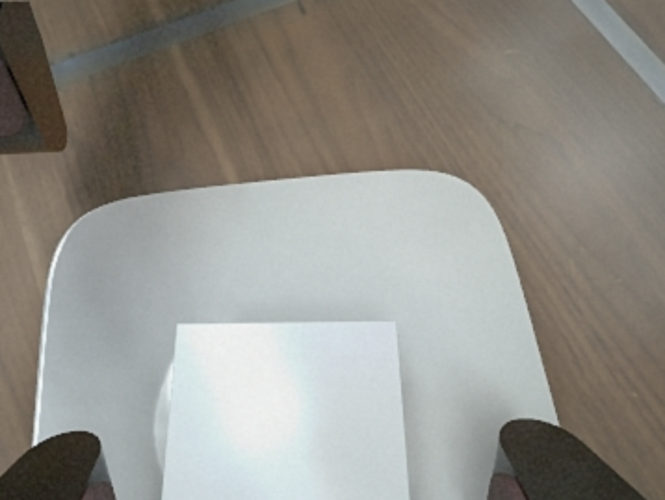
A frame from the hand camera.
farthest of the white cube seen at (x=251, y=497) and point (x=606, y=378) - point (x=606, y=378)
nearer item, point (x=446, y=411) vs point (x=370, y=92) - point (x=446, y=411)
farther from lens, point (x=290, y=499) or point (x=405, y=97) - point (x=405, y=97)
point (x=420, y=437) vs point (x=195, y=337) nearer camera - point (x=195, y=337)
